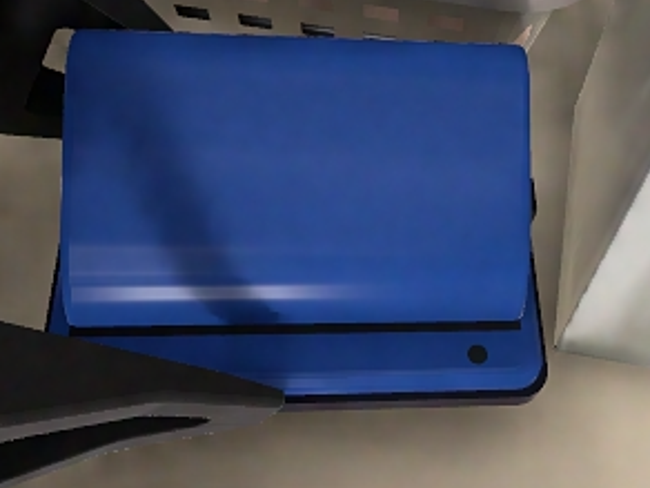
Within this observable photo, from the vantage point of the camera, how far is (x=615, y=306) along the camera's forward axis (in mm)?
233

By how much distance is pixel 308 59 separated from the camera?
21.0 cm

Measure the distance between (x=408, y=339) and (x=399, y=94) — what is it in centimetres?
5.7

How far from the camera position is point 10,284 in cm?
28.0

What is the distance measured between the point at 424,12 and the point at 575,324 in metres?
0.097

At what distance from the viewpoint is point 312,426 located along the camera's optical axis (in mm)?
258

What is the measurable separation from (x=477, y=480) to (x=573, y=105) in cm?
13.1

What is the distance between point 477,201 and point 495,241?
0.033ft

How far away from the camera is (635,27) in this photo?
0.218 m

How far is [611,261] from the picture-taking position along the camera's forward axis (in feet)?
0.702

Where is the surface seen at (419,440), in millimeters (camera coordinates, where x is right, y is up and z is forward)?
(26, -53, 256)

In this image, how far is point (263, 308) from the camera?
0.215 m

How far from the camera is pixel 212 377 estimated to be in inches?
7.68

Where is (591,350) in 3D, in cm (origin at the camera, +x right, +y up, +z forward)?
(7.6, -3.1, 26.1)
